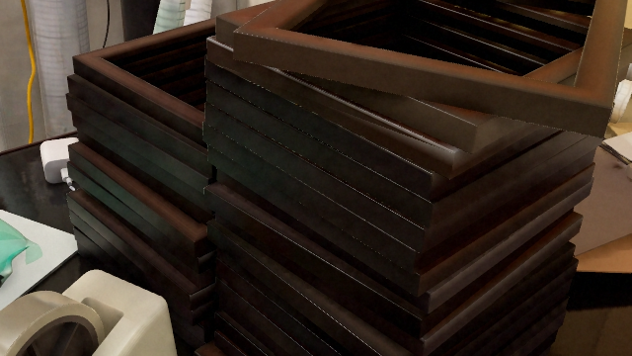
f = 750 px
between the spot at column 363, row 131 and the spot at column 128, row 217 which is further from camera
The spot at column 128, row 217 is further.
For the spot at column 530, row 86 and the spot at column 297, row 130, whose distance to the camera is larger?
Looks like the spot at column 297, row 130.
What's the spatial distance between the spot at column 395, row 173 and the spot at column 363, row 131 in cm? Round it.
roughly 3 centimeters
